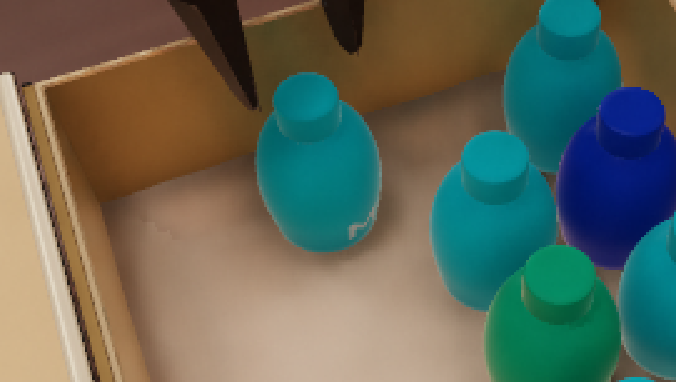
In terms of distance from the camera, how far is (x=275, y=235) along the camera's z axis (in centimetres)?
25.7

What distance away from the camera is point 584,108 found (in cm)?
24.0

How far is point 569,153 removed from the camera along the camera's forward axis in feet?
0.751

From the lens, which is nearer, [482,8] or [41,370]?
[41,370]

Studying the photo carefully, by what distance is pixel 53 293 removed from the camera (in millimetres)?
193

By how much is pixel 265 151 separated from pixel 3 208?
0.055 m

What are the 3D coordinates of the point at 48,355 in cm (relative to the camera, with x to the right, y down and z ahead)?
(-4.7, 2.7, 18.6)

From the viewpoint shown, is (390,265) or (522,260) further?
(390,265)

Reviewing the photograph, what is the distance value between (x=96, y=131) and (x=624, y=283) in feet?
0.376

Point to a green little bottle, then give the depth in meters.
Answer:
(527, 365), 0.203 meters

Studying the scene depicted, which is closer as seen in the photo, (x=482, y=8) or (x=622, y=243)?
(x=622, y=243)

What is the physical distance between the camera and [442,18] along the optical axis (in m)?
0.250

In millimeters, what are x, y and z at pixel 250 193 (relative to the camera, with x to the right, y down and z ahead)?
(-20, 1, 261)

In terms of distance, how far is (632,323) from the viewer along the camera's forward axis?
216 mm

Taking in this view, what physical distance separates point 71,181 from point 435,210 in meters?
0.071

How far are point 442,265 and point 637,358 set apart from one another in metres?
0.045

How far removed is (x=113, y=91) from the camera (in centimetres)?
23.6

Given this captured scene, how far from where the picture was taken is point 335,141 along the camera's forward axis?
230 millimetres
